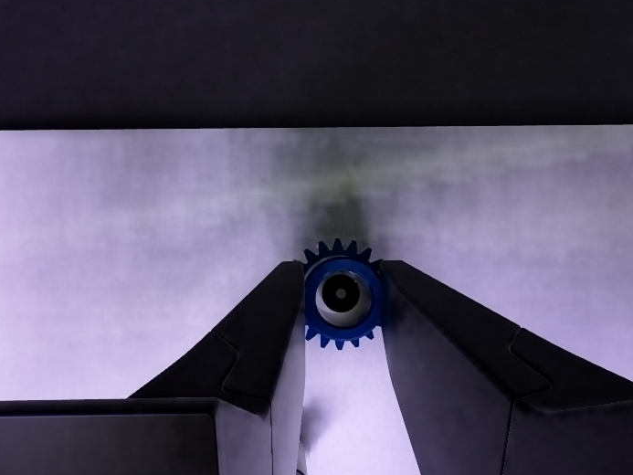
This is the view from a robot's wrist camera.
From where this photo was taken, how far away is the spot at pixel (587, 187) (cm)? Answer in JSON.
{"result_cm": 13.9}
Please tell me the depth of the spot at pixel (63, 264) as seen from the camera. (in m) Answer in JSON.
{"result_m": 0.131}
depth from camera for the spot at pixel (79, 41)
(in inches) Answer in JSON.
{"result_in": 5.4}
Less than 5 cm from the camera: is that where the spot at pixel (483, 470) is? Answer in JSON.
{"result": false}
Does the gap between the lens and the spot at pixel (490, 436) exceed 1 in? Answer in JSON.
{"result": true}
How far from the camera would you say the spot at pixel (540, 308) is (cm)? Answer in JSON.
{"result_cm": 13.8}
